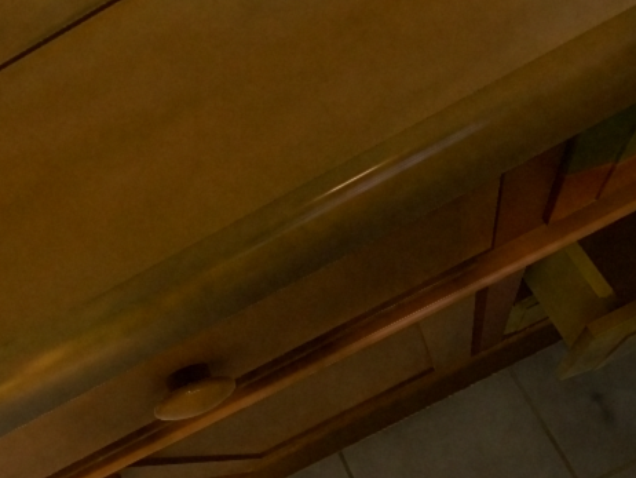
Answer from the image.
Prompt: Please report the distance between the lens and point <567, 382>.
a) 0.88 m
b) 1.72 m
Response: a

Prompt: Say the depth of point <442, 402>.
a) 0.91 m
b) 0.42 m
Response: a

Prompt: How much farther than point <18, 314> is point <437, 387> from the camera?
a) 0.09 m
b) 0.73 m
c) 0.36 m
d) 0.18 m
Response: b

Prompt: What's the camera's distance to point <439, 225>?
a) 0.52 m
b) 0.29 m
Response: b

Prompt: Check whether the distance from the camera to point <215, 199> is below 0.1 m.
a) No
b) Yes
Response: a

Prompt: How far back from the lens is point <402, 68>?
a) 0.23 m
b) 0.13 m
c) 0.08 m
d) 0.05 m
Response: b

